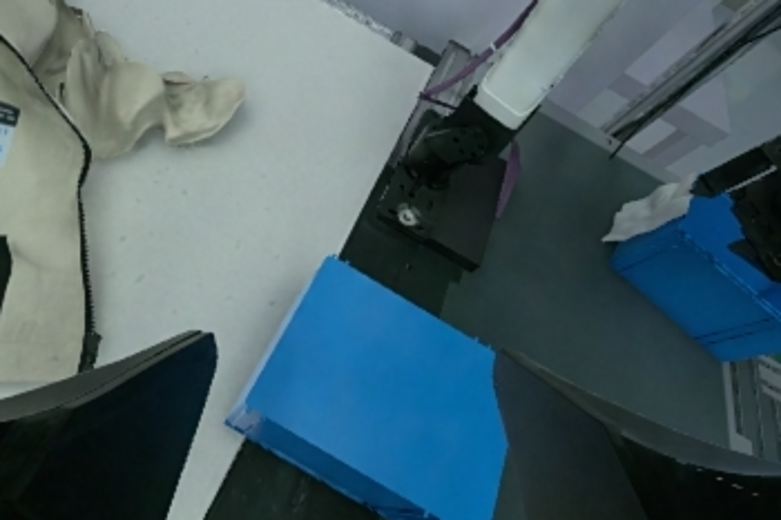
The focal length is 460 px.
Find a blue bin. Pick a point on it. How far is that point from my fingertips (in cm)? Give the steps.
Where the fingertips would meet: at (352, 338), depth: about 14.1 cm
Blue bin: at (418, 378), depth: about 35.2 cm
Forward = object depth - fingertip depth = 35.2 - 14.1 = 21.1 cm
Right of the fingertips: about 5.4 cm
Down from the fingertips: about 9.0 cm
Total distance = sqrt(forward^2 + right^2 + down^2) = sqrt(21.1^2 + 5.4^2 + 9.0^2) = 23.6 cm
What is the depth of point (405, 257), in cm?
53.0
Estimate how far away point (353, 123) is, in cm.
61.3
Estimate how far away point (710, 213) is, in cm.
63.3
